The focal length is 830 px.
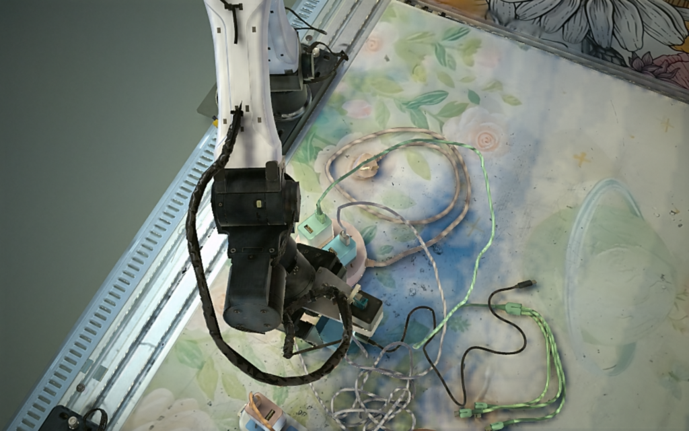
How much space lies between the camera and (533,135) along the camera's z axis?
1166 millimetres

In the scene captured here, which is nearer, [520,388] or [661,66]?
[520,388]

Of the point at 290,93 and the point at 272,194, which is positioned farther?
the point at 290,93

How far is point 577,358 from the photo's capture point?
1.01 m

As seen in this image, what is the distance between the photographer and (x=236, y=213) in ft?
2.68

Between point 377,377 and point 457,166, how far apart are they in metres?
0.32

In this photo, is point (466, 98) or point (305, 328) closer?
point (305, 328)

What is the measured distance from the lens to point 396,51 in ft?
4.09

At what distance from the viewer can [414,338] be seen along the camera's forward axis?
1.04 m

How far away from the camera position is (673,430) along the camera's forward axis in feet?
3.18

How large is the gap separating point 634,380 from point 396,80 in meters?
0.53

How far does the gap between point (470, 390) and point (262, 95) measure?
45.3 centimetres

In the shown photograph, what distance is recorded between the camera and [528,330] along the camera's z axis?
1034mm

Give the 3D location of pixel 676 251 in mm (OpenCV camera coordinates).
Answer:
(432, 47, 1075)

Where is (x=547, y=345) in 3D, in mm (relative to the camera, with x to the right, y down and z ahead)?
(249, 159, 1013)

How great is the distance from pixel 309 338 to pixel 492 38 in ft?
1.88

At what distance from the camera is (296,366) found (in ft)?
3.37
